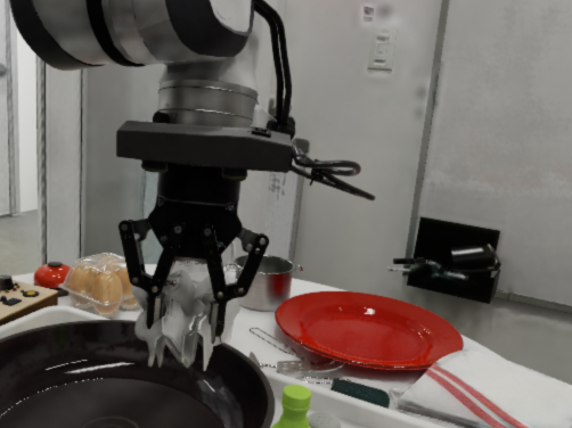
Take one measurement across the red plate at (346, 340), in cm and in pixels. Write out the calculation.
Actual size ≈ 25.5 cm
Opposite edges: (274, 314), (463, 346)
Size in the image = sqrt((463 - 274)^2 + (346 - 314)^2) = 192 px
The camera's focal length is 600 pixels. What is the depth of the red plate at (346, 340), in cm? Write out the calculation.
Depth = focal length * actual size / size in the image = 600 * 25.5 / 192 = 79.7 cm
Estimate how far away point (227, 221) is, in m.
0.534
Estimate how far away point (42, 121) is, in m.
2.247
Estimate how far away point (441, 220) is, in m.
1.643
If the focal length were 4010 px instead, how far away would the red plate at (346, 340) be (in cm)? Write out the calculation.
Depth = focal length * actual size / size in the image = 4010 * 25.5 / 192 = 532.6 cm
